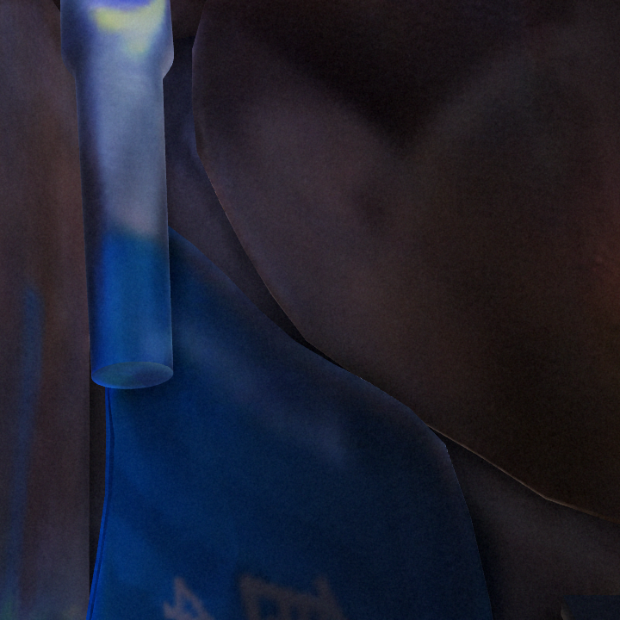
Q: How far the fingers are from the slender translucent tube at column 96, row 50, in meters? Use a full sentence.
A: Right now, the slender translucent tube at column 96, row 50 is 0.121 meters from the gripper tips.
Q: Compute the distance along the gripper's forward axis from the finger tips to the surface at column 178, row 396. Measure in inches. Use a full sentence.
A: The forward offset of the surface at column 178, row 396 from the gripper's fingertips along the approach axis is 2.4 inches.
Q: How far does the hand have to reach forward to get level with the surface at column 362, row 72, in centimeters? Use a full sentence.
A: Counting only the direction the gripper points, the surface at column 362, row 72 is ahead of the jaw tips by 13.4 centimeters.
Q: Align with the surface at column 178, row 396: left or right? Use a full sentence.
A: Relative to my fingers, the surface at column 178, row 396 is on my left.
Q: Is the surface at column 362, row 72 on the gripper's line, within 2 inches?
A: nope
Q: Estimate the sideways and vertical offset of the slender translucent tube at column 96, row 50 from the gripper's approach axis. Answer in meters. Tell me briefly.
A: Move 0.029 meters to the left and 0.068 meters up.
